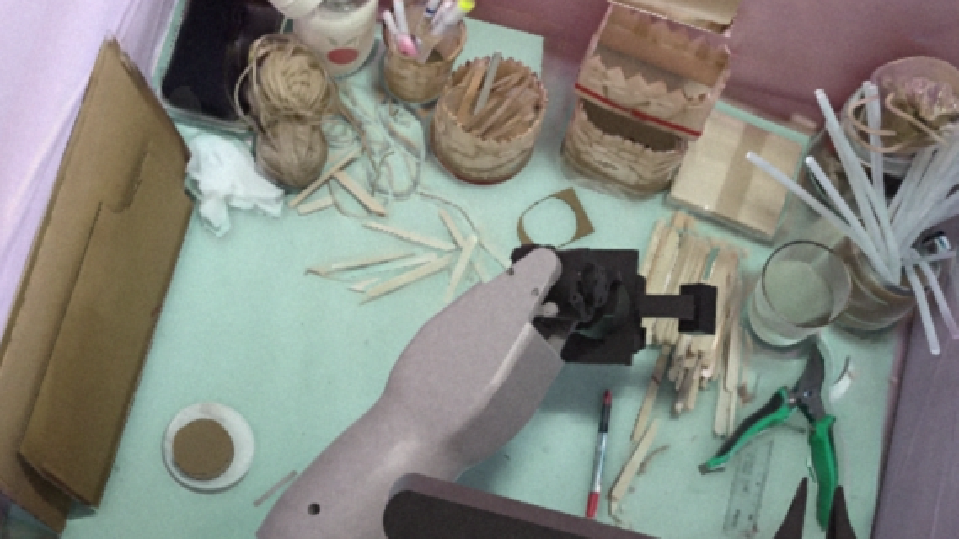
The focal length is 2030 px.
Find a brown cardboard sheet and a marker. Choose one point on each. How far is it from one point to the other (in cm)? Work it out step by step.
Brown cardboard sheet: pixel (118, 346), depth ~ 182.7 cm
Marker: pixel (599, 455), depth ~ 187.4 cm
Offset across the image ~ 45.0 cm
Depth offset = 187.4 - 182.7 = 4.7 cm
Total distance = sqrt(offset across the image**2 + depth offset**2) = sqrt(45.0**2 + 4.7**2) = 45.2 cm
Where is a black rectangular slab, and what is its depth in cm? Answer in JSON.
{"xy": [214, 9], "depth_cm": 198.2}
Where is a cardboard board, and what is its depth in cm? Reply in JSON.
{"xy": [26, 352], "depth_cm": 165.5}
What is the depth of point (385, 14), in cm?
189.6
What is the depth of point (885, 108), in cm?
176.6
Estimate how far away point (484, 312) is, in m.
1.641
